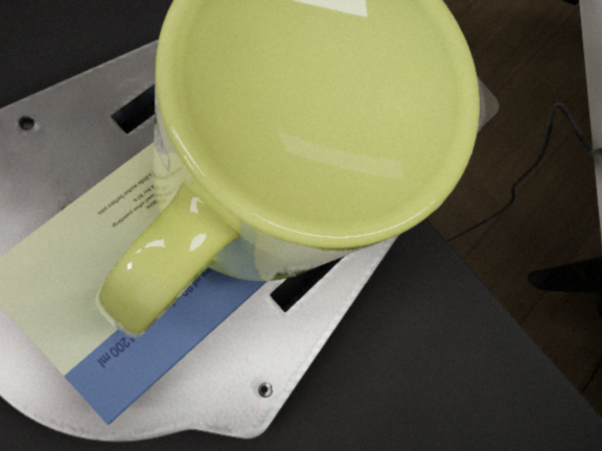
distance from camera to the yellow green mug seen at (292, 169) (centimetres)?
13.4 cm
distance from camera to the surface at (323, 403) (centimetres)?
28.4 cm
distance from camera to the surface at (1, 422) (centimetres)?
24.7 cm
distance from camera to the surface at (409, 346) (centimetres)?
30.1 cm
distance from camera to the surface at (24, 220) (centimetres)?
24.4 cm
distance from camera to the surface at (583, 430) (centimetres)?
31.8 cm
